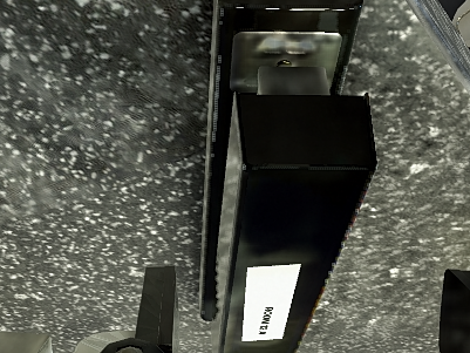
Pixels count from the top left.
forward distance from fingertips along the gripper's axis to the surface at (x=429, y=343) ... 138 millimetres
the surface at (x=429, y=343) left-right relation to gripper ... right
